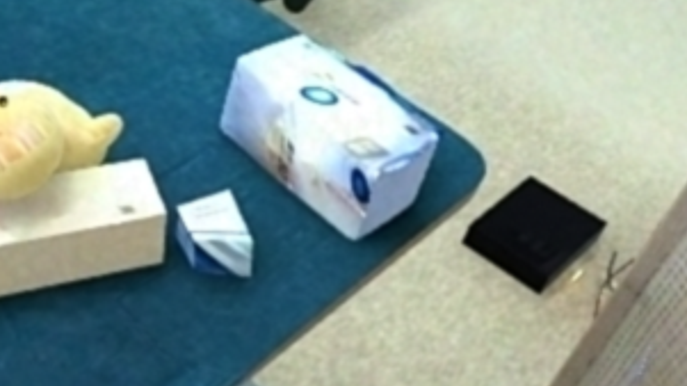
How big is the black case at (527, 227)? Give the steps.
Actual size ≈ 20.4 cm
Edge pixels: (493, 204), (574, 260)
Size in the image = sqrt((574 - 493)^2 + (260 - 204)^2) = 98 px
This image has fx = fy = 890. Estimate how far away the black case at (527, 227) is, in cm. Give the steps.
Depth = focal length * actual size / size in the image = 890 * 20.4 / 98 = 185.3 cm
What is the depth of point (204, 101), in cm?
101.0
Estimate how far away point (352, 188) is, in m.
0.857
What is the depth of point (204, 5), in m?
1.132
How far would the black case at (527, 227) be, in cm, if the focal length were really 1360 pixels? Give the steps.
Depth = focal length * actual size / size in the image = 1360 * 20.4 / 98 = 283.1 cm
